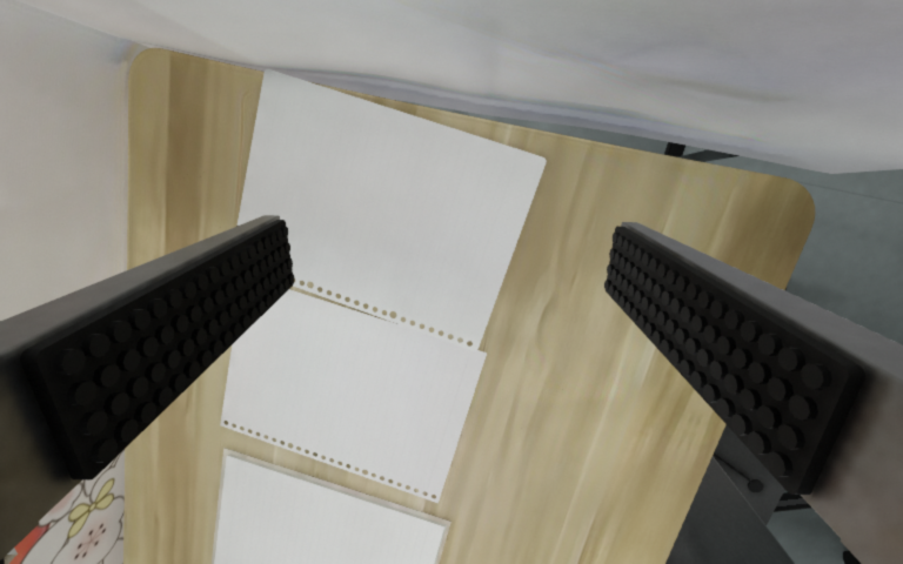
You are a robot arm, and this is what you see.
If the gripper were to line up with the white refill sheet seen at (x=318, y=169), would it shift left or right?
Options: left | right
left
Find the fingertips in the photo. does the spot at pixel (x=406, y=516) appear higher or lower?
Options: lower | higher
lower
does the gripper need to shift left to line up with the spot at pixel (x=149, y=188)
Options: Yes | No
Yes
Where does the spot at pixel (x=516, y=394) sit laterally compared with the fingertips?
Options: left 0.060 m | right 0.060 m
right 0.060 m
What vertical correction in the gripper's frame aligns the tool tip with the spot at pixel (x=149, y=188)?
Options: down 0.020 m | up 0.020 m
down 0.020 m
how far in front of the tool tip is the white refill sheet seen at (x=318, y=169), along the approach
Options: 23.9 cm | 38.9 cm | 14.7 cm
23.9 cm
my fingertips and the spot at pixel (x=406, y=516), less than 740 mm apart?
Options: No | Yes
Yes
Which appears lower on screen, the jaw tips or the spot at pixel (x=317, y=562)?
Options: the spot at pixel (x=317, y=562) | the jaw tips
the spot at pixel (x=317, y=562)
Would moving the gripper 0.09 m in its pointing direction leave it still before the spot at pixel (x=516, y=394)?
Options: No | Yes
Yes
